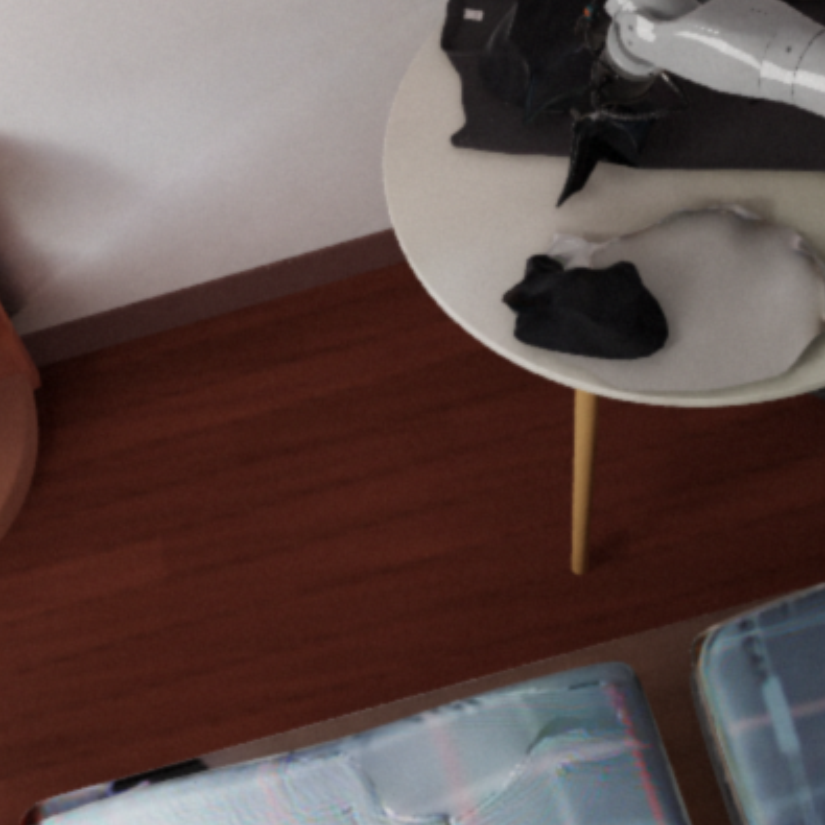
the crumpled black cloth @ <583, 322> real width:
0.3 feet.
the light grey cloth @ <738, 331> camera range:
7.2 feet.
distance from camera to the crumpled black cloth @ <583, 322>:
7.2 feet.
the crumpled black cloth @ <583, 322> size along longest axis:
0.6 feet.
